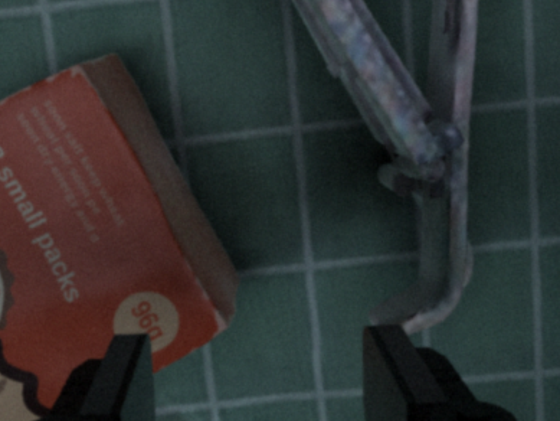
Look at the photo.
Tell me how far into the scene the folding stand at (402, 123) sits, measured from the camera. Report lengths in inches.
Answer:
roughly 7.7in
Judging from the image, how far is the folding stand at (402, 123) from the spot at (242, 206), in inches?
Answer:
roughly 3.1in
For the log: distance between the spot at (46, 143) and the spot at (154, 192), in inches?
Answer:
roughly 1.2in
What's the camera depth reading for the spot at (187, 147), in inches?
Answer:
roughly 10.0in
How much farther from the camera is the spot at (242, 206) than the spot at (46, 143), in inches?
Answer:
roughly 2.3in
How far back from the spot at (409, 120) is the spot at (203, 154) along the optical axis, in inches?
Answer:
roughly 2.3in
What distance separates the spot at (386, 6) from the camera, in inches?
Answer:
roughly 9.8in
